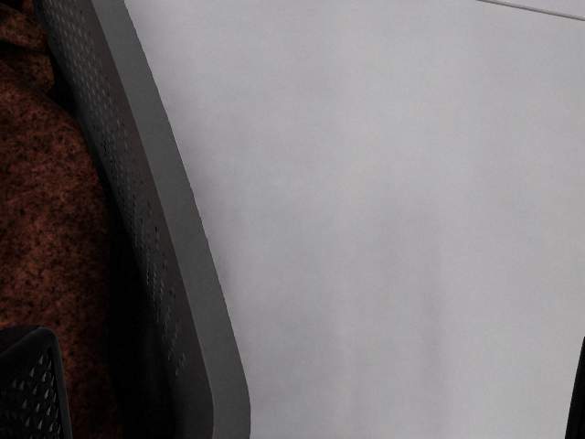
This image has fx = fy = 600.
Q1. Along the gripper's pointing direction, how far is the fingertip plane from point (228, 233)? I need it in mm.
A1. 270 millimeters

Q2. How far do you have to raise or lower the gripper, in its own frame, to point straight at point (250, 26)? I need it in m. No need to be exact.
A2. up: 0.03 meters

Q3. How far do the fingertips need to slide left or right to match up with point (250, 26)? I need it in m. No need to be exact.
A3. left: 0.03 meters

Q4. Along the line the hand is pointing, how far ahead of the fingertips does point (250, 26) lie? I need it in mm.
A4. 371 millimeters

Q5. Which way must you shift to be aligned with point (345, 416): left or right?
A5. right

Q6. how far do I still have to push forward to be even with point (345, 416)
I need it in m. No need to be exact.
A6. 0.21 meters

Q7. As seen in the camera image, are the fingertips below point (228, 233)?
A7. yes

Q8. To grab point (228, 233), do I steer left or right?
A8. left

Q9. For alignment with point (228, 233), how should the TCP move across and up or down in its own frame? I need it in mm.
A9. left: 42 millimeters / down: 84 millimeters

